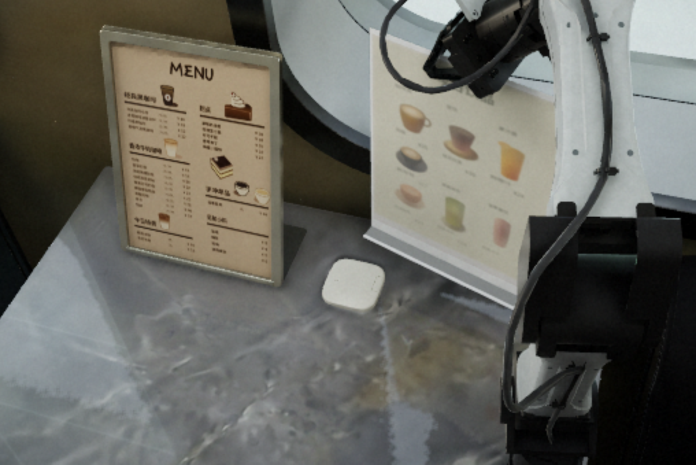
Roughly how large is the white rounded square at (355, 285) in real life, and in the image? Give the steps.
True size ≈ 6.9 cm
Edge pixels: (327, 276), (380, 294)
Apparent size = √((380 - 327)² + (294 - 276)²) = 56 px
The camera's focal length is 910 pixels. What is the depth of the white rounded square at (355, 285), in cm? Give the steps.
Distance = focal length × true size / apparent size = 910 × 6.9 / 56 = 112.1 cm
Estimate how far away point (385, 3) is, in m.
1.239
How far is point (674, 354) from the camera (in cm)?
95.6
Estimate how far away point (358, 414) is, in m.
0.986
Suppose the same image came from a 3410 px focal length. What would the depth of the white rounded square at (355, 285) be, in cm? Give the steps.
Distance = focal length × true size / apparent size = 3410 × 6.9 / 56 = 420.2 cm
